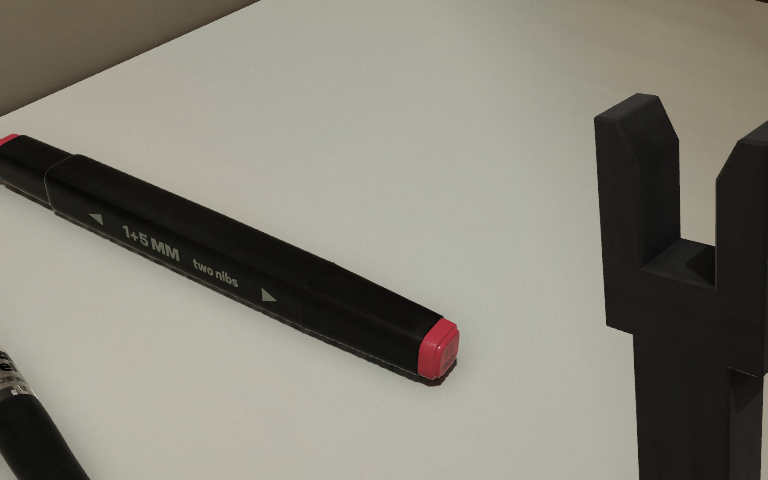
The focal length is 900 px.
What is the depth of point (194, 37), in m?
0.363
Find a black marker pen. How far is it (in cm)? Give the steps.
Position in the image: (96, 190)
Edges: (167, 264), (195, 203)
Span in the image = √((195 − 167)² + (264 − 203)²) = 67 px
Actual span ≈ 1.8 cm
Depth = focal length × actual span ÷ span in the image = 900 × 1.8 ÷ 67 = 24.2 cm
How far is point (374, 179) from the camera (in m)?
0.283
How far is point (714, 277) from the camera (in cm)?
7.9
